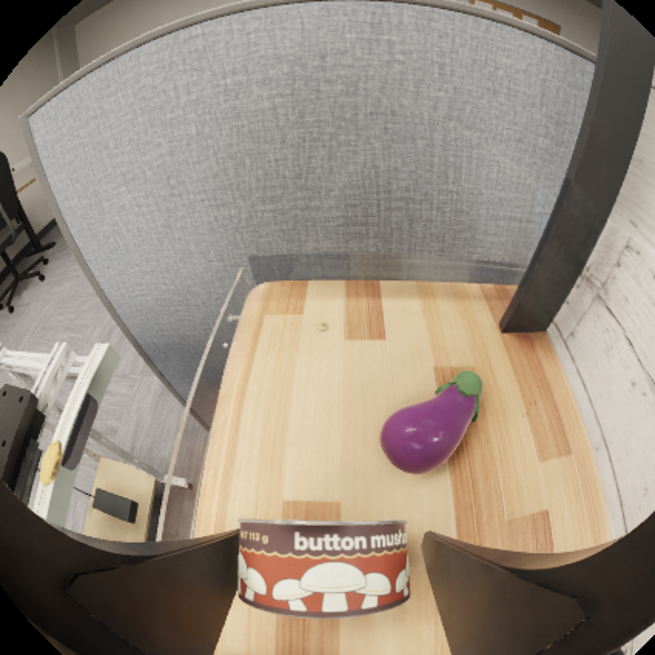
spatial distance the spot at x=253, y=640 to the purple eggplant at x=412, y=438 (cm): 13.7
lens-to-purple eggplant at x=412, y=438 distance (cm): 13.6
camera range to the spot at x=581, y=460 (cm): 12.5
lens-to-spot at x=483, y=518 distance (cm): 11.7
greater camera distance (the spot at x=378, y=470, the spot at x=148, y=393): spot at x=148, y=393
far object the spot at x=534, y=356 vs the spot at x=272, y=523: spot at x=534, y=356
the spot at x=253, y=640 distance from lens (cm): 8.2
line length the spot at x=378, y=470 to the spot at x=483, y=518 (cm): 6.5
